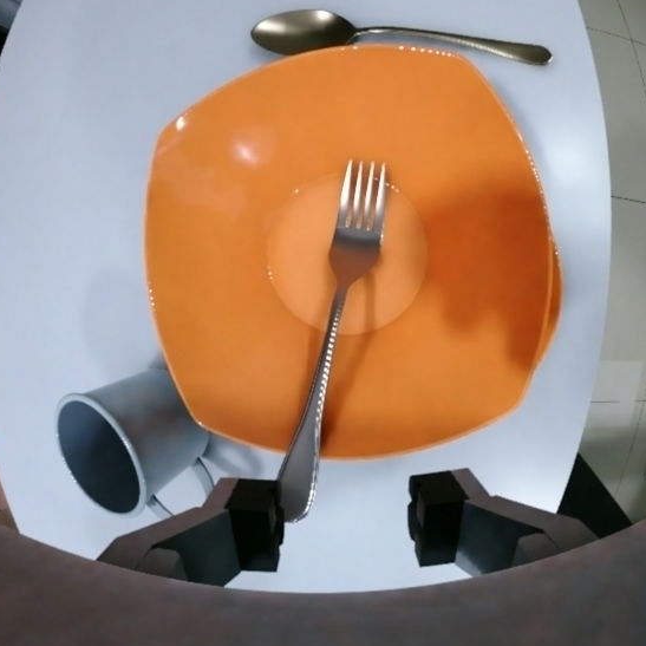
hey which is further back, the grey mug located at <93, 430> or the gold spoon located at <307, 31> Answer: The grey mug.
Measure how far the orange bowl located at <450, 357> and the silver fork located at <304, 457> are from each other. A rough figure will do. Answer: 9 cm.
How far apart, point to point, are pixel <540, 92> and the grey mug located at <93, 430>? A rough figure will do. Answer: 39 cm.
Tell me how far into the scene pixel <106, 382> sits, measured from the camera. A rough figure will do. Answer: 28 cm.
